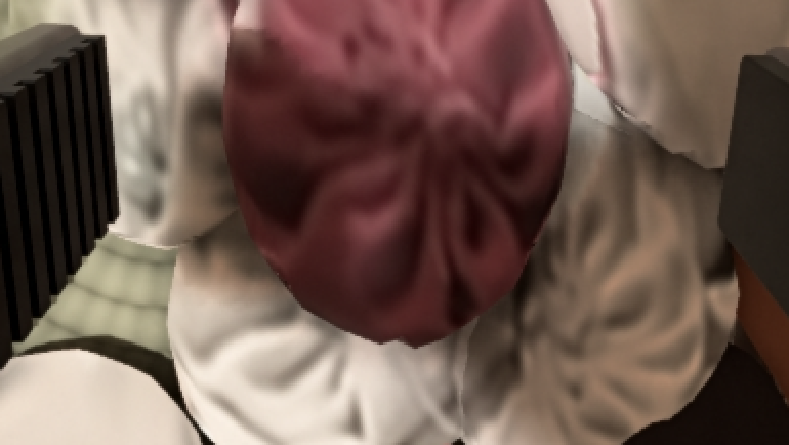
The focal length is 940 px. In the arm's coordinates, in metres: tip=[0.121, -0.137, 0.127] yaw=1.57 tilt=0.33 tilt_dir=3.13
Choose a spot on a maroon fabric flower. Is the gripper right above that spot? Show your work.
Maroon fabric flower: pixel (369, 33)
Spot straight below the gripper: (420, 120)
Offset right in the picture ≈ -0.008 m
Offset up in the picture ≈ 0.012 m
Picture right, in the arm's axes = (cos(yaw), sin(yaw)) = (cos(1.57), sin(1.57)) = (0.001, 1.000)
Picture up, in the arm's axes = (-sin(yaw), cos(yaw)) = (-1.000, 0.001)
Move = offset right × picture right + offset up × picture up = -0.008 × (0.001, 1.000) + 0.012 × (-1.000, 0.001) = (-0.012, -0.008) m
Target = tip + move = (0.121, -0.137) + (-0.012, -0.008) = (0.109, -0.145) m
Distance to move = √((-0.012)² + (-0.008)²) = 0.014 m
Lined up (within 0.02 m)? 0.014 < 0.02, so yes
